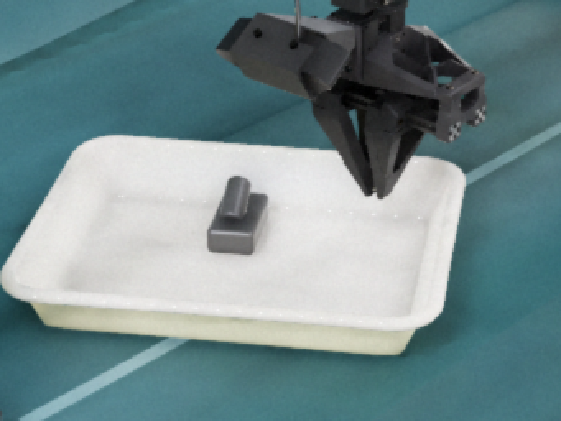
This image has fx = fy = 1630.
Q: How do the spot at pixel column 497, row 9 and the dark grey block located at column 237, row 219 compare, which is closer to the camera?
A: dark grey block located at column 237, row 219
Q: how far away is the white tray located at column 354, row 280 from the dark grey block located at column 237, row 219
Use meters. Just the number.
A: 0.098
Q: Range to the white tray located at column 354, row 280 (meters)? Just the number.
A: 1.134
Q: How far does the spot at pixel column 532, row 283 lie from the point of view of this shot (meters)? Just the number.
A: 1.127
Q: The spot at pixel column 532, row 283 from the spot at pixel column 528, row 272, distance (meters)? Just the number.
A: 0.015
